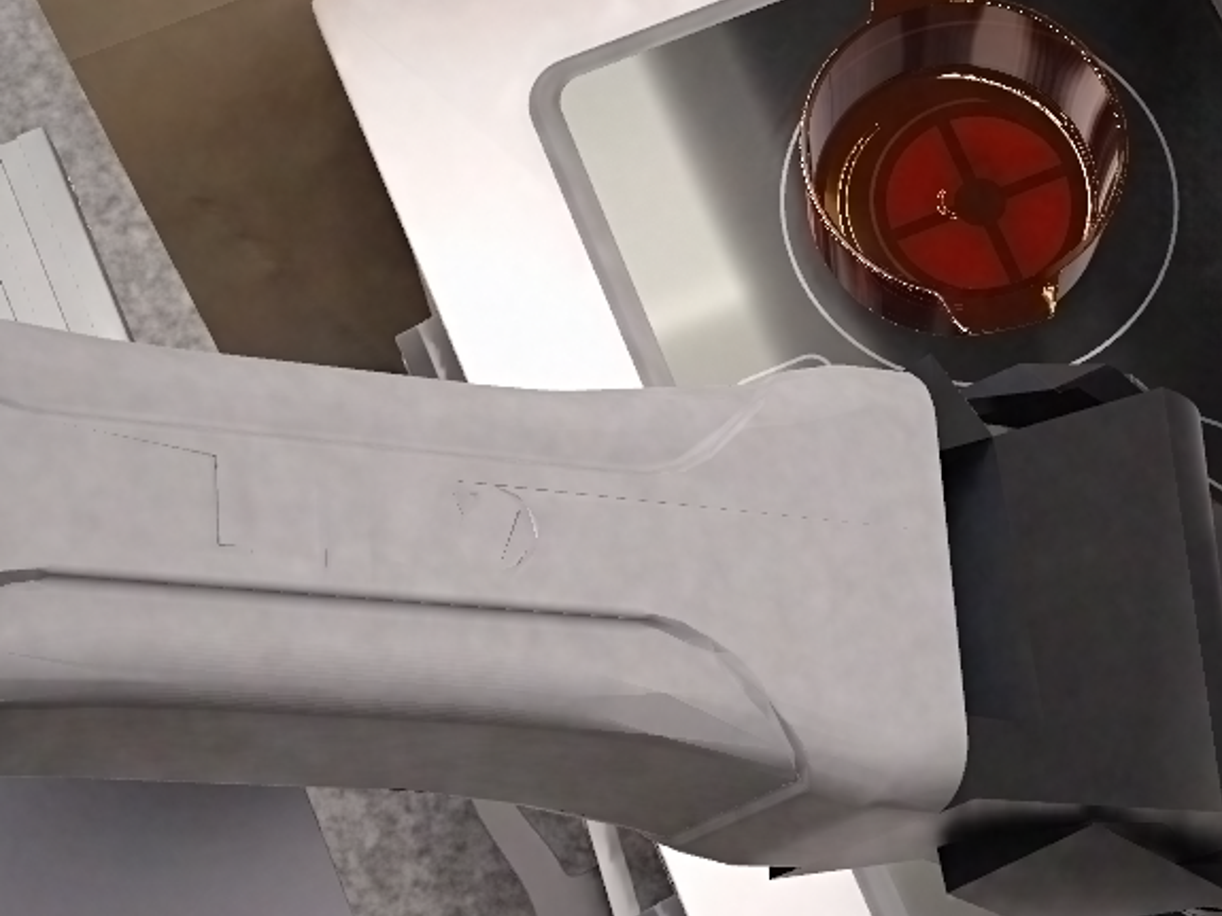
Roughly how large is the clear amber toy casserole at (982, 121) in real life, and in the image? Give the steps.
Real size ≈ 9.0 cm
Opposite edges: (865, 307), (1047, 18)
Size in the image = √((1047 - 865)² + (307 - 18)²) = 342 px
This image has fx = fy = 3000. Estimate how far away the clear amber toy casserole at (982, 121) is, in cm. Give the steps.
Distance = focal length · real size / size in the image = 3000 · 9.0 / 342 = 78.9 cm
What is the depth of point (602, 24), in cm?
83.3
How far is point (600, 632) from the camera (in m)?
0.40
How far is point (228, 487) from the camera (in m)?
0.37
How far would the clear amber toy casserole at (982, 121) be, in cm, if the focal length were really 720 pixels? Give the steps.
Distance = focal length · real size / size in the image = 720 · 9.0 / 342 = 18.9 cm
